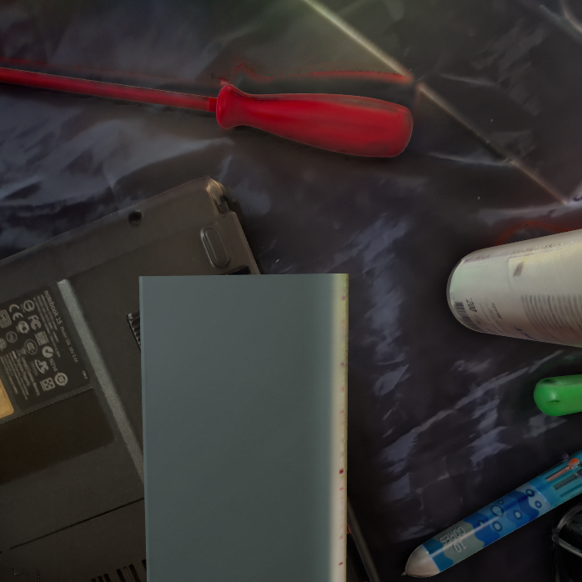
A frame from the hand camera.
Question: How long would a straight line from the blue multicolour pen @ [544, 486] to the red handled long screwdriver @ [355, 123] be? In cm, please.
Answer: 22.4

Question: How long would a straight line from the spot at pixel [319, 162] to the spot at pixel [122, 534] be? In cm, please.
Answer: 22.8

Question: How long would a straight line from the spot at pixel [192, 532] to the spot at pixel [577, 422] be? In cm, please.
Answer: 27.7

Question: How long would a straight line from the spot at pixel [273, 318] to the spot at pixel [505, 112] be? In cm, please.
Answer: 25.3

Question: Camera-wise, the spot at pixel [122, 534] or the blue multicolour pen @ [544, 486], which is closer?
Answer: spot at pixel [122, 534]

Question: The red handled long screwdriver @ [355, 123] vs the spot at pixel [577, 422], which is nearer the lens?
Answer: red handled long screwdriver @ [355, 123]

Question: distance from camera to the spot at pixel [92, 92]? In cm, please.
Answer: 26.5

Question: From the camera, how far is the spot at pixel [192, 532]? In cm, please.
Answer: 10.1

